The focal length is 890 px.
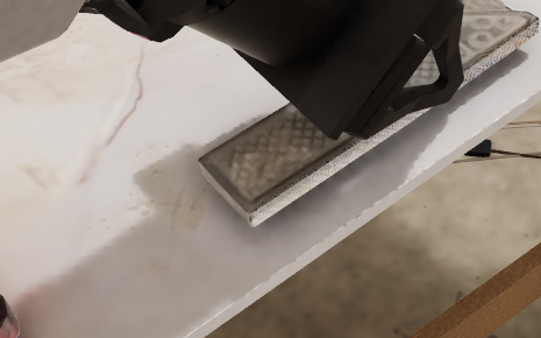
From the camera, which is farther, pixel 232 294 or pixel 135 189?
pixel 135 189

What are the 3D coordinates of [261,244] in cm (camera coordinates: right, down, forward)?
(-0.4, 3.2, 38.7)

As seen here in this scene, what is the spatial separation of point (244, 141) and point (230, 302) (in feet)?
0.239

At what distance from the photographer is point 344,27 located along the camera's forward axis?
32.6 centimetres

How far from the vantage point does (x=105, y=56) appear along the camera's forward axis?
1.567 ft

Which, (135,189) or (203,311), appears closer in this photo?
(203,311)

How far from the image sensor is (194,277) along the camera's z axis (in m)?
0.381

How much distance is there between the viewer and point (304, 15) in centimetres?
30.9

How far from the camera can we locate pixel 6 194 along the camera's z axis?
0.426 m

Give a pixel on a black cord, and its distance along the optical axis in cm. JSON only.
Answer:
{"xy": [483, 147], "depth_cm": 149.7}

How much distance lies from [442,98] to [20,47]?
24.3 cm

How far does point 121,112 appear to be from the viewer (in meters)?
0.449

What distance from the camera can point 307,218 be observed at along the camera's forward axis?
0.392 metres

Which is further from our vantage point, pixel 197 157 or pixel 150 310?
pixel 197 157

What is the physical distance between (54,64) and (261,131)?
14.1 cm

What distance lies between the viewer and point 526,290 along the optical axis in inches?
40.32

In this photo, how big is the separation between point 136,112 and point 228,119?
4.8 cm

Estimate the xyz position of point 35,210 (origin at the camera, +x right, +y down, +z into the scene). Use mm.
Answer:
(-109, 19, 417)
